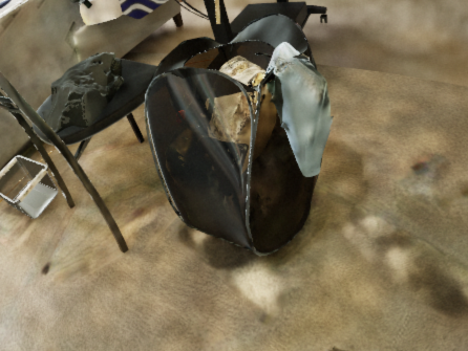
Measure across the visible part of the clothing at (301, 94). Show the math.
True size: about 30.9 cm
Endpoints: (285, 42), (321, 160)
Size in the image = sqrt((321 - 285)^2 + (160 - 42)^2) = 123 px
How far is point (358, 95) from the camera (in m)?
1.476
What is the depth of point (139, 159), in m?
1.544
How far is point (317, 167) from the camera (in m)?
0.848
